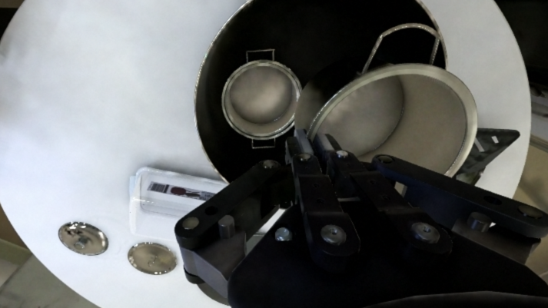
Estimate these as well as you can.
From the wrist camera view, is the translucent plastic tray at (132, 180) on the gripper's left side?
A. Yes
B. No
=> A
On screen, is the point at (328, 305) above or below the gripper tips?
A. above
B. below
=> B
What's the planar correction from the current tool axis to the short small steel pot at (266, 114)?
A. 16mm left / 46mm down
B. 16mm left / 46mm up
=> A
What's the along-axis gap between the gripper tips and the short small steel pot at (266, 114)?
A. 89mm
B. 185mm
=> B
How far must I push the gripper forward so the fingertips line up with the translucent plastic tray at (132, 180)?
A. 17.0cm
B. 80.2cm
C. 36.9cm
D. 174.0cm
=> A
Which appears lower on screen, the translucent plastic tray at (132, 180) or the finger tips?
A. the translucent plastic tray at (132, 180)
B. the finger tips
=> A
